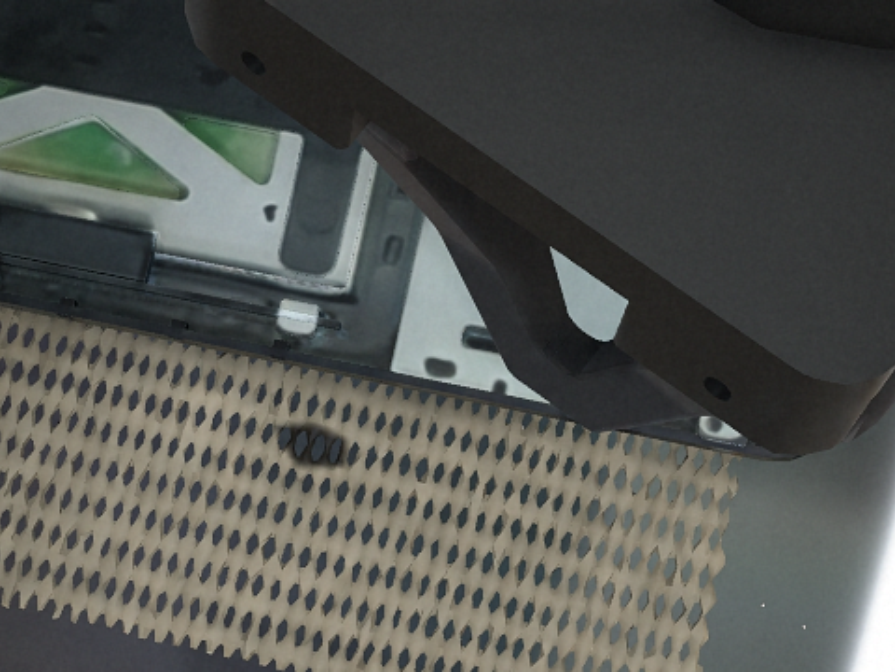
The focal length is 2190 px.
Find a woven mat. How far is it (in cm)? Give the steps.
Pixel: (420, 447)
Endpoints: (262, 665), (321, 377)
Size in pixels = √((321 − 262)² + (665 − 377)²) = 294 px
Physical size ≈ 5.2 cm
Depth = focal length × physical size / size in pixels = 2190 × 5.2 / 294 = 38.7 cm
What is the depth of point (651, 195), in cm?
16.3
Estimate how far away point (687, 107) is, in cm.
16.7
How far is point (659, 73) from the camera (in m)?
0.17
